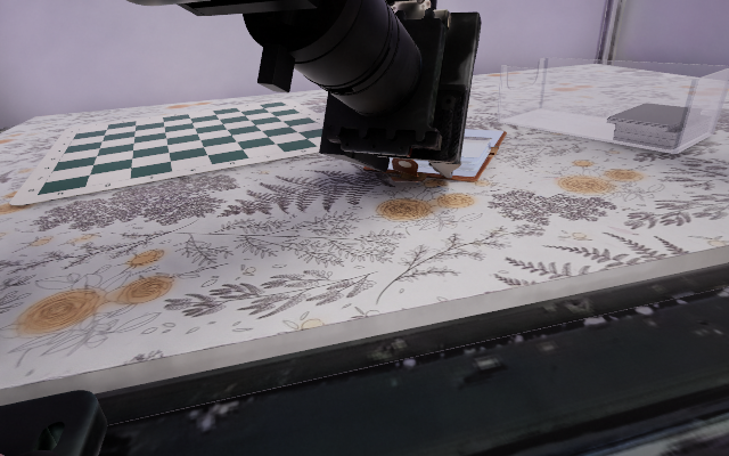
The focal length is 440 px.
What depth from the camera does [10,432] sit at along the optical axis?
125 millimetres

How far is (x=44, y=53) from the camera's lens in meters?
0.72

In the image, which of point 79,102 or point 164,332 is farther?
point 79,102

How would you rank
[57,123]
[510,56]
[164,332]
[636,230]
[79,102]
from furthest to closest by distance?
[510,56] → [79,102] → [57,123] → [636,230] → [164,332]

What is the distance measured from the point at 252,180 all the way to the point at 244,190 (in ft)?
0.08

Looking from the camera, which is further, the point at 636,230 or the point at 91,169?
the point at 91,169

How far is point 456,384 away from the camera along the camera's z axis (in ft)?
0.55

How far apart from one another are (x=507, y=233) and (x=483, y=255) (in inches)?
1.36

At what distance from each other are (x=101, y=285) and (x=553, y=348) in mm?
239

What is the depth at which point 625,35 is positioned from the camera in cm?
91.2

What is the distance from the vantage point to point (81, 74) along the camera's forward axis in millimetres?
747

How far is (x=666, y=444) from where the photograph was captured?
13.7 centimetres

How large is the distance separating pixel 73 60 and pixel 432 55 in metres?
0.73

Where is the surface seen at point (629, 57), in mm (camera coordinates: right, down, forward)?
(556, -357, 913)

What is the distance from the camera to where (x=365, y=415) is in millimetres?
158

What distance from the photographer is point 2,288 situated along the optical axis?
0.822 feet

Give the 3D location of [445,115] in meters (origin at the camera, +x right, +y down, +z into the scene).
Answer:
(0.053, -0.073, 0.284)

